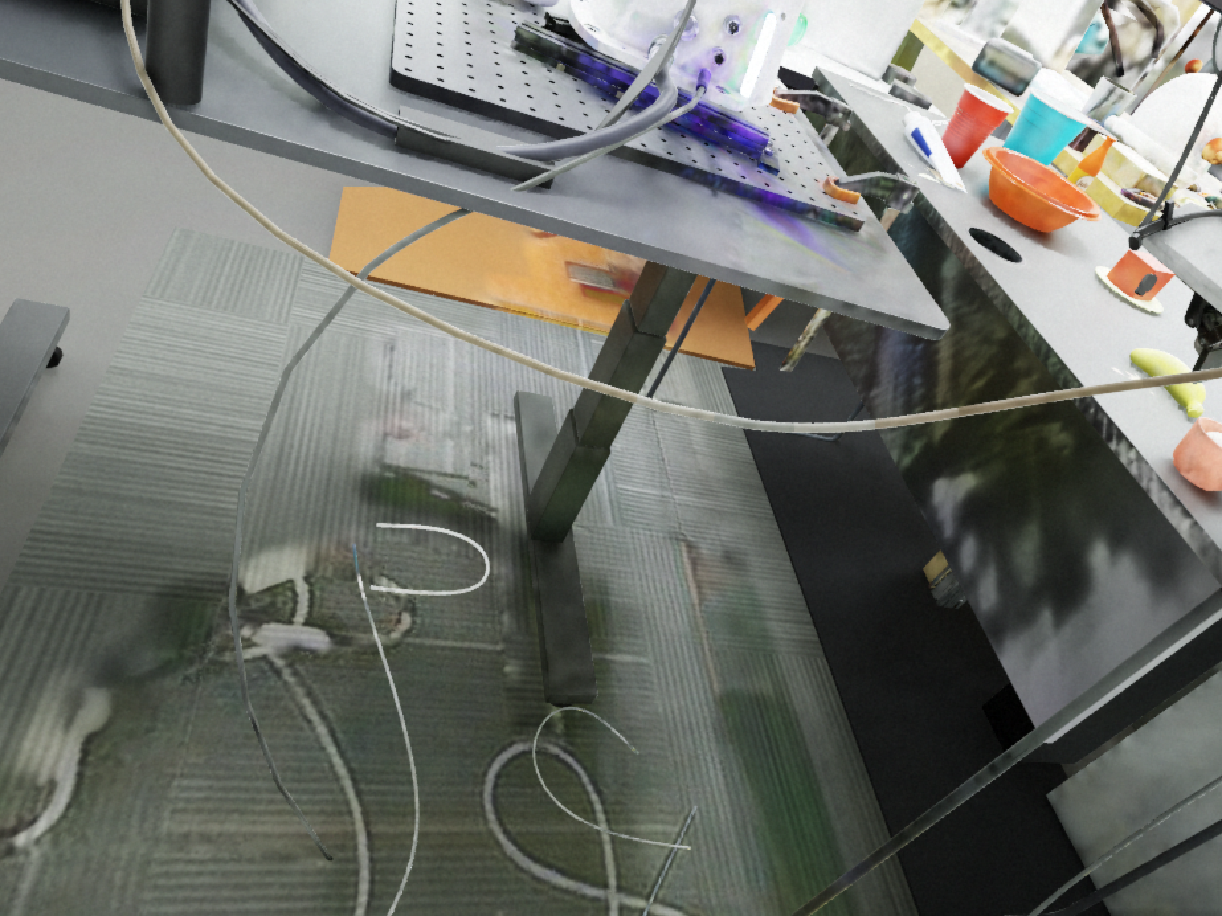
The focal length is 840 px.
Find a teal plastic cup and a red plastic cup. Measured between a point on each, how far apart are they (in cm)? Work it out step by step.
Teal plastic cup: pixel (1057, 122), depth ≈ 120.4 cm
Red plastic cup: pixel (987, 113), depth ≈ 115.8 cm
Difference in the image plane ≈ 12.0 cm
Depth difference = 120.4 − 115.8 = 4.6 cm
Straight-line distance = √(difference in the image plane² + depth difference²) = √(12.0² + 4.6²) = 12.9 cm
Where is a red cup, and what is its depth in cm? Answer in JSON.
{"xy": [1221, 474], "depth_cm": 69.6}
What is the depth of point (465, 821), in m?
1.009
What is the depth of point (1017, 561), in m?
0.825
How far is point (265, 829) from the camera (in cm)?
92.1
